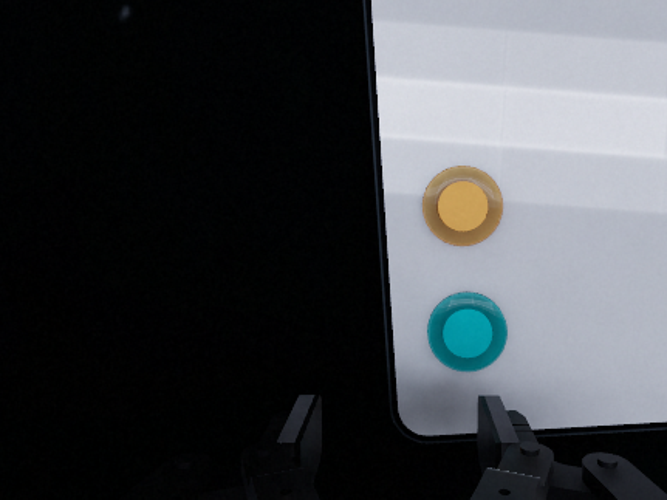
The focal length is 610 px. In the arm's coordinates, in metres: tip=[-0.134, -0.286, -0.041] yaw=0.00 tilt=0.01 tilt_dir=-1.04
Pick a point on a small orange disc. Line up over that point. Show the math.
Small orange disc: pixel (449, 214)
Going straight down, the gripper lands at: (400, 390)
Gap right in the image ≈ 0.018 m
Gap up in the image ≈ 0.068 m
Image right, in the arm's axes = (cos(yaw), sin(yaw)) = (cos(0.00), sin(0.00)) = (1.000, 0.000)
Image up, in the arm's axes = (-sin(yaw), cos(yaw)) = (0.000, 1.000)
Move = gap right × image right + gap up × image up = 0.018 × (1.000, 0.000) + 0.068 × (0.000, 1.000) = (0.018, 0.068) m
Goal = tip + move = (-0.134, -0.286) + (0.018, 0.068) = (-0.116, -0.218) m
Distance to move = √(0.018² + 0.068²) = 0.070 m
Already lined up (within 0.02 m)? 0.070 ≥ 0.02, so no
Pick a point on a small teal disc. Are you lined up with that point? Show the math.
Small teal disc: pixel (457, 327)
Going straight down, the gripper lands at: (400, 390)
Gap right in the image ≈ 0.021 m
Gap up in the image ≈ 0.026 m
Image right, in the arm's axes = (cos(yaw), sin(yaw)) = (cos(0.00), sin(0.00)) = (1.000, 0.000)
Image up, in the arm's axes = (-sin(yaw), cos(yaw)) = (0.000, 1.000)
Move = gap right × image right + gap up × image up = 0.021 × (1.000, 0.000) + 0.026 × (0.000, 1.000) = (0.021, 0.026) m
Goal = tip + move = (-0.134, -0.286) + (0.021, 0.026) = (-0.113, -0.260) m
Distance to move = √(0.021² + 0.026²) = 0.033 m
Lined up (within 0.02 m)? 0.033 ≥ 0.02, so no
